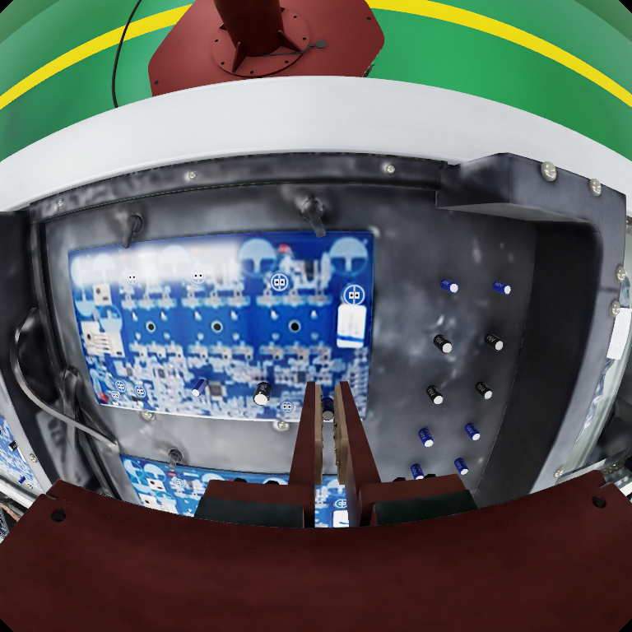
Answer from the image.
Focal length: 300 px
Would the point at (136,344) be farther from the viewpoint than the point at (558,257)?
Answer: Yes
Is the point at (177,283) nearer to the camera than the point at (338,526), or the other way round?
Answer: I'd say the point at (177,283).
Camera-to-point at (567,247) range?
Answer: That's 4.0 inches.
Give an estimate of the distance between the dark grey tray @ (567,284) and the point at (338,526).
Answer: Looks like 8.1 inches.
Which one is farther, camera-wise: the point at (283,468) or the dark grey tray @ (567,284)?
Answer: The point at (283,468) is further away.
